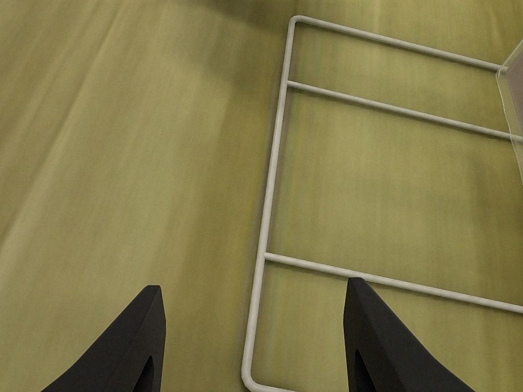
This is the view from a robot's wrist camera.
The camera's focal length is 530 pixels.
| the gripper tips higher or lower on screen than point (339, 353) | Higher. |
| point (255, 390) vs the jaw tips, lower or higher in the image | Lower. |
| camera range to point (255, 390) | 22 cm. |
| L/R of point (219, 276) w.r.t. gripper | Left. |
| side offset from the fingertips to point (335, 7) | 6 cm right. |
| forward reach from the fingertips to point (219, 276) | 10 cm. |
